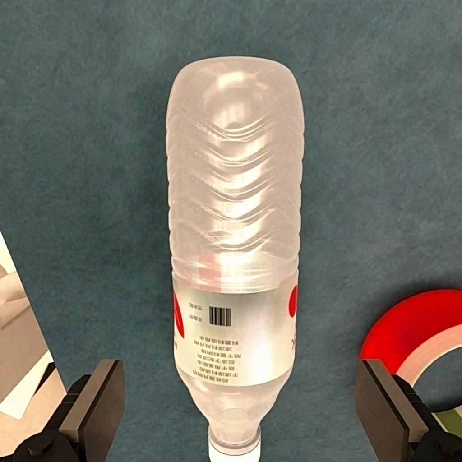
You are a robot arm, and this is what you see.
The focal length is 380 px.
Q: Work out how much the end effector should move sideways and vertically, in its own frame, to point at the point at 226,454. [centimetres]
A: Move 0.6 centimetres left and 8.8 centimetres down.
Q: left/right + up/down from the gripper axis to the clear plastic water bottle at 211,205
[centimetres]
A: Go 1.2 centimetres left and 5.9 centimetres up.
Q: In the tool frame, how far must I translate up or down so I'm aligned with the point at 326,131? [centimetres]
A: The gripper should go 9.3 centimetres up.
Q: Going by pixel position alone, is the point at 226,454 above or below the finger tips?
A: The point at 226,454 appears below the finger tips in the photo.
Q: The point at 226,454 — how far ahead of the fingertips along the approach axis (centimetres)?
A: Approximately 5.5 centimetres.
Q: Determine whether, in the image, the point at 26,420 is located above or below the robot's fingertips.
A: The point at 26,420 appears below the robot's fingertips in the image.
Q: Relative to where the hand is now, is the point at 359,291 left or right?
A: The point at 359,291? right.
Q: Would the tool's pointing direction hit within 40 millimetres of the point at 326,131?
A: nope
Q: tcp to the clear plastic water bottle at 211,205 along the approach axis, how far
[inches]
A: Roughly 1.4 inches.
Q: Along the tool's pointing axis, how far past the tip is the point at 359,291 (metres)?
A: Roughly 0.102 metres ahead of the tips.
